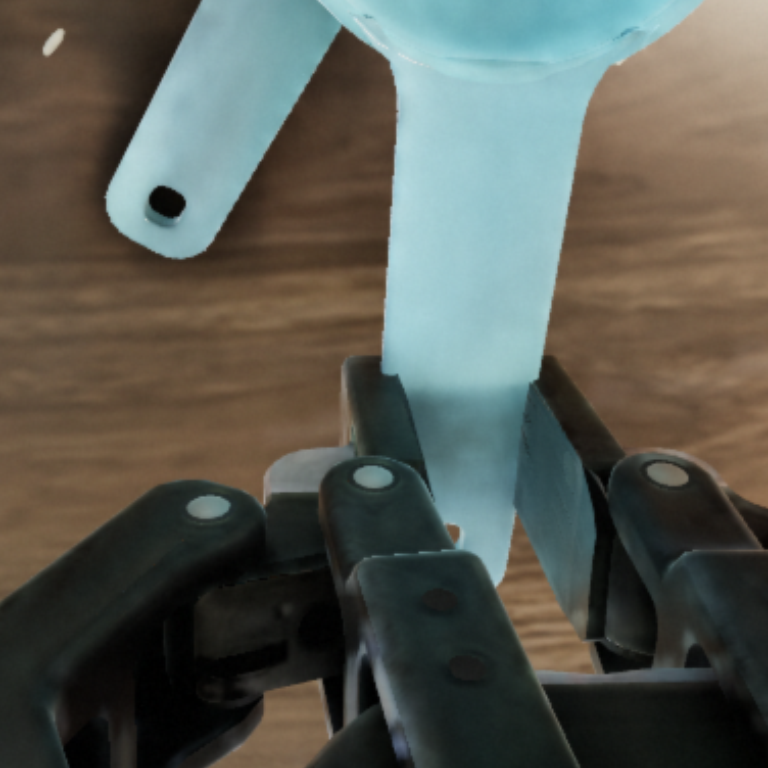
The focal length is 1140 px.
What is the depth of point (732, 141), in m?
0.226
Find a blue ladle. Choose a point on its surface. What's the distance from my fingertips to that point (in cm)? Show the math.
Where the fingertips would meet: pixel (445, 409), depth ≈ 17.2 cm
Blue ladle: pixel (205, 115), depth ≈ 20.2 cm
Ahead = object depth - fingertip depth = 20.2 - 17.2 = 3.0 cm
Right of the fingertips ≈ -4.0 cm
Down from the fingertips ≈ -4.9 cm
Straight-line distance = sqrt(ahead^2 + right^2 + down^2) = sqrt(3.0^2 + (-4.0)^2 + (-4.9)^2) = 7.0 cm
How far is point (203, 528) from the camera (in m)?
0.114
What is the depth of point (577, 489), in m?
0.138
